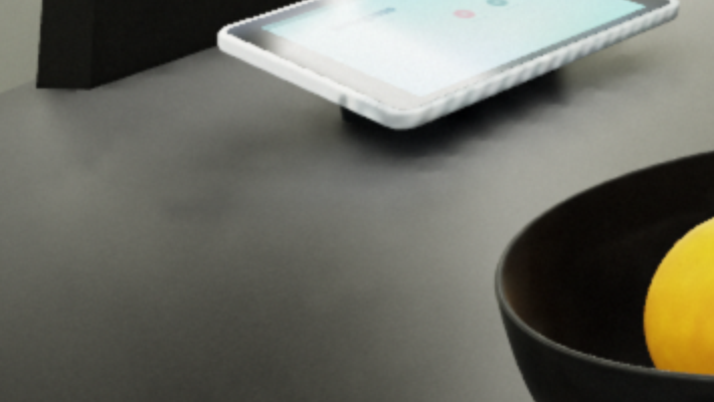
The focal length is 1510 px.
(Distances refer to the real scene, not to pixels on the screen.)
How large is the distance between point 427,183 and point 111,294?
18.7 cm

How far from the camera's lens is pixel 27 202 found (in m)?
0.974

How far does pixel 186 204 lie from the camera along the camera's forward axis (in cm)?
90.4

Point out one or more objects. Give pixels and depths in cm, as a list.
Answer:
- white tablet (542, 21): 98.6 cm

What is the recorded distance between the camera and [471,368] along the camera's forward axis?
607 millimetres

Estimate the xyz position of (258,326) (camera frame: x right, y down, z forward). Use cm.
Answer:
(-4.5, 5.7, 69.7)

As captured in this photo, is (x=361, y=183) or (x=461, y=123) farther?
(x=461, y=123)

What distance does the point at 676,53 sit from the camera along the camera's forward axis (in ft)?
3.354

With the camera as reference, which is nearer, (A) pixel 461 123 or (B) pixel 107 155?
(A) pixel 461 123

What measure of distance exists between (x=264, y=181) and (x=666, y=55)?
0.302m

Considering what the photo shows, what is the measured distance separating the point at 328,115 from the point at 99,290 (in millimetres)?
294

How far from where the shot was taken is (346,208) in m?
0.837

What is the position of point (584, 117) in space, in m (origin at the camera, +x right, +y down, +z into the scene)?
(0.139, -0.051, 0.916)

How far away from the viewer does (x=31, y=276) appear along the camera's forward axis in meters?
0.831

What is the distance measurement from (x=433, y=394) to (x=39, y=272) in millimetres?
317

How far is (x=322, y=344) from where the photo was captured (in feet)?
2.171

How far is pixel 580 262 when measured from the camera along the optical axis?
449 mm
